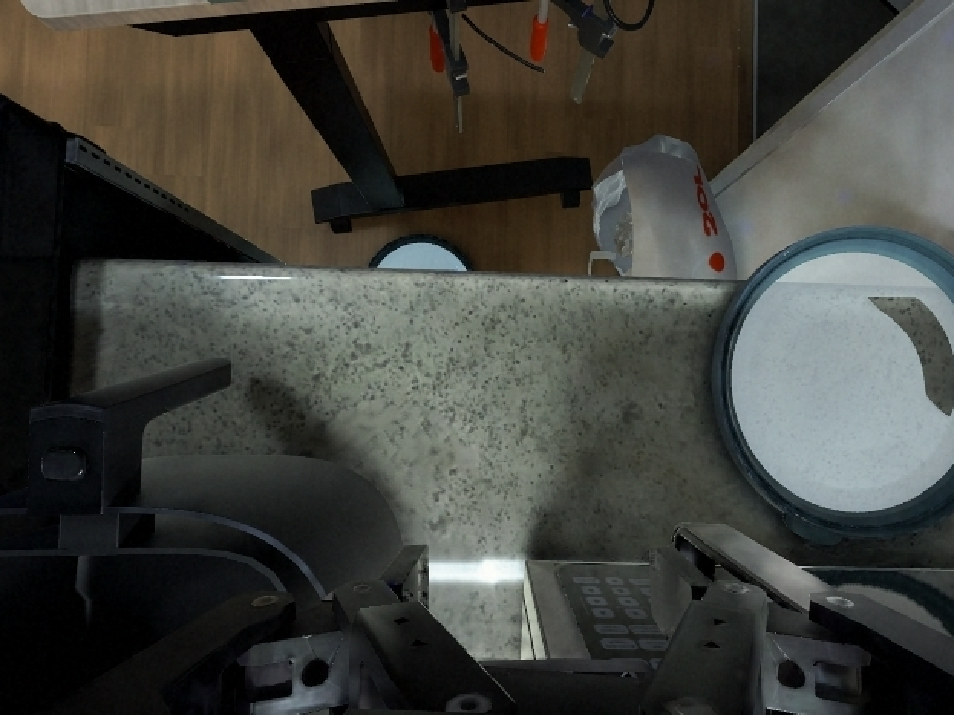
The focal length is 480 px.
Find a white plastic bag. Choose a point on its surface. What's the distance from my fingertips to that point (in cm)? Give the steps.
Where the fingertips would meet: pixel (537, 571), depth ≈ 15.5 cm
White plastic bag: pixel (680, 235), depth ≈ 100.1 cm
Forward = object depth − fingertip depth = 100.1 − 15.5 = 84.6 cm
Right of the fingertips ≈ 34.0 cm
Down from the fingertips ≈ -34.0 cm
Straight-line distance = √(forward² + right² + down²) = √(84.6² + 34.0² + (-34.0)²) = 97.3 cm
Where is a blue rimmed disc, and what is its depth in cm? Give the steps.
Location: (899, 469)
Edges: (795, 243), (935, 523)
Size in the image = √((935 − 795)² + (523 − 243)²) = 313 px
Physical size ≈ 26.1 cm
Distance = focal length × physical size ÷ size in the image = 480 × 26.1 ÷ 313 = 40.0 cm
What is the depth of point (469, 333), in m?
0.40
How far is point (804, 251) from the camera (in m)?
0.40
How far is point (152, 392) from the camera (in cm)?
25.8
